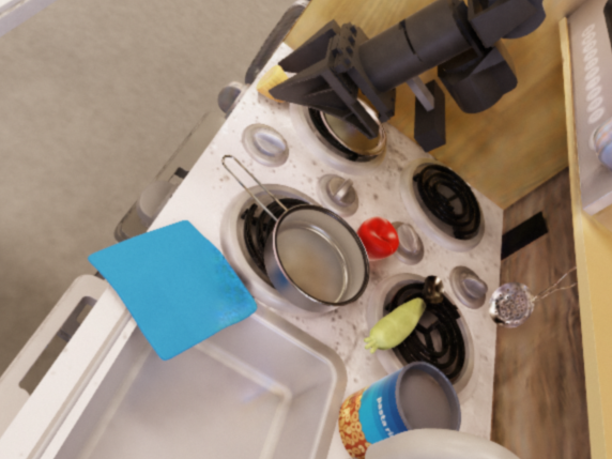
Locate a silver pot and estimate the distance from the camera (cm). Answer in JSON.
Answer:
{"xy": [309, 259], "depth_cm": 52.2}

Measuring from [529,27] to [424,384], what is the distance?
1.084 ft

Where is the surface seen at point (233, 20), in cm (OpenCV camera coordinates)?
(-21.2, -62.4, 168.0)

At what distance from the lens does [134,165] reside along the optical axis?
1.245 metres

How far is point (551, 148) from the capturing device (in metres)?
0.693

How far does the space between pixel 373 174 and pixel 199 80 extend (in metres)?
0.942

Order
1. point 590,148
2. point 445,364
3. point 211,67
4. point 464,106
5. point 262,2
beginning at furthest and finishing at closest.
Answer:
point 262,2 > point 211,67 > point 464,106 > point 445,364 > point 590,148

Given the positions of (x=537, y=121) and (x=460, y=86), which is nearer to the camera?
(x=460, y=86)

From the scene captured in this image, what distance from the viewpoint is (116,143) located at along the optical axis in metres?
1.248

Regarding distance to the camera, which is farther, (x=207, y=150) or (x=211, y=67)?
(x=211, y=67)

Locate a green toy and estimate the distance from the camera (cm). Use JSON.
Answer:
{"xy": [408, 311], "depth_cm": 53.8}

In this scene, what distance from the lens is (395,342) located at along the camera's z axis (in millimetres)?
511

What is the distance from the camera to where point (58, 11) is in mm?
1346

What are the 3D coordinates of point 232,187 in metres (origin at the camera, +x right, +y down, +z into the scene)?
(-0.068, -0.040, 0.544)

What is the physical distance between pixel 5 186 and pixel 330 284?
80.7 cm

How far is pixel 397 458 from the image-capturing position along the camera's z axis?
30.4 cm

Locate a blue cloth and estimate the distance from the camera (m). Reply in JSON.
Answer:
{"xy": [167, 268], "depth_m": 0.458}

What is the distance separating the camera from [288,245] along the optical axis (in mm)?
517

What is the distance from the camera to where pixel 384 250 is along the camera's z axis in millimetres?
559

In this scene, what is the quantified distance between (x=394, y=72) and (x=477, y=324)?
296 mm
